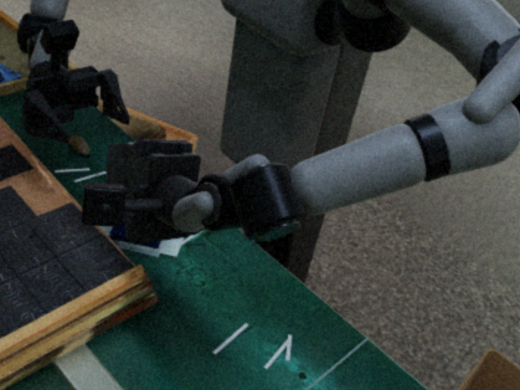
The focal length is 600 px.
the plate at x=14, y=244 measured width (centimetres): 5.4
